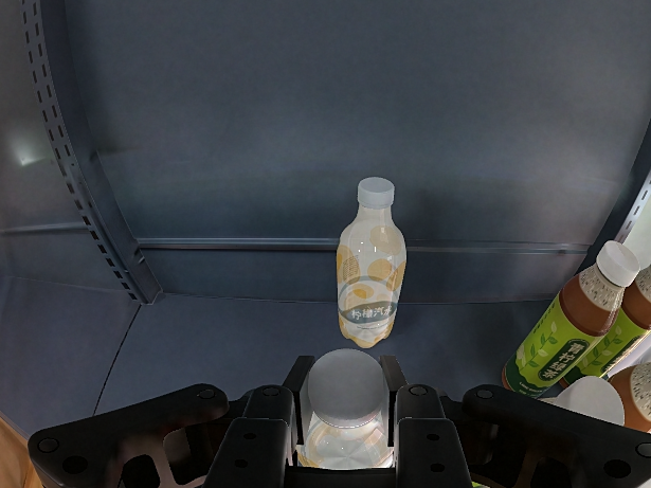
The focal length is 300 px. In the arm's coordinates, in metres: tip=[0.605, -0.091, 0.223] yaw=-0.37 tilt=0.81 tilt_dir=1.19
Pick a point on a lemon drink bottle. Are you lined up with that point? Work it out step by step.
Lemon drink bottle: pixel (377, 291)
Going straight down, the gripper lands at: (349, 448)
Error right in the image ≈ 0.027 m
Error up in the image ≈ 0.124 m
Image right, in the arm's axes = (cos(yaw), sin(yaw)) = (cos(-0.37), sin(-0.37)) = (0.932, -0.362)
Image up, in the arm's axes = (-sin(yaw), cos(yaw)) = (0.362, 0.932)
Move = error right * image right + error up * image up = 0.027 * (0.932, -0.362) + 0.124 * (0.362, 0.932) = (0.070, 0.106) m
Target = tip + move = (0.605, -0.091) + (0.070, 0.106) = (0.675, 0.015) m
Length of the move = sqrt(0.070^2 + 0.106^2) = 0.127 m
Lined up (within 0.02 m)? 0.127 >= 0.02, so no
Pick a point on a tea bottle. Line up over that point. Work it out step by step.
Tea bottle: pixel (536, 372)
Going straight down, the gripper lands at: (349, 448)
Error right in the image ≈ 0.192 m
Error up in the image ≈ 0.048 m
Image right, in the arm's axes = (cos(yaw), sin(yaw)) = (cos(-0.37), sin(-0.37)) = (0.932, -0.362)
Image up, in the arm's axes = (-sin(yaw), cos(yaw)) = (0.362, 0.932)
Move = error right * image right + error up * image up = 0.192 * (0.932, -0.362) + 0.048 * (0.362, 0.932) = (0.196, -0.025) m
Target = tip + move = (0.605, -0.091) + (0.196, -0.025) = (0.801, -0.116) m
Length of the move = sqrt(0.196^2 + (-0.025)^2) = 0.198 m
Lined up before the move (within 0.02 m)? 0.198 >= 0.02, so no
